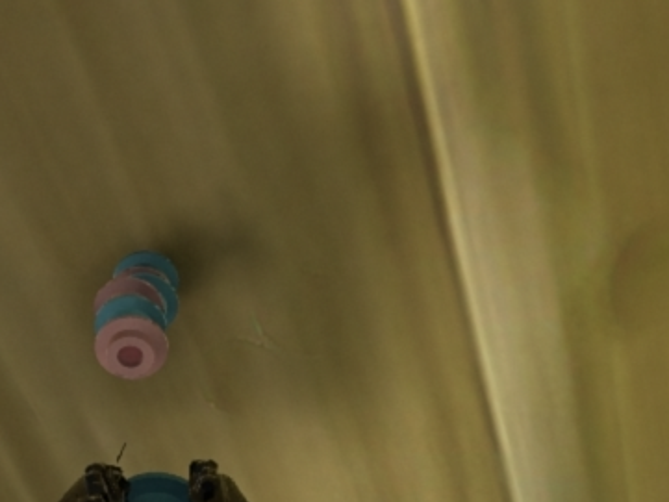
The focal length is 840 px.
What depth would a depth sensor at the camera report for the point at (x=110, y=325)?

13 centimetres

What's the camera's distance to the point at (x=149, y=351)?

13 centimetres

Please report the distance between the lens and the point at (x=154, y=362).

13 centimetres

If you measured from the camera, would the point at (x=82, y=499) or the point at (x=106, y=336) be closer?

the point at (x=82, y=499)

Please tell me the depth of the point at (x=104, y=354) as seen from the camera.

13 centimetres

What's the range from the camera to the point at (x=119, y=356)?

13 centimetres

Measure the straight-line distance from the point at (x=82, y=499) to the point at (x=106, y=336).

6 centimetres

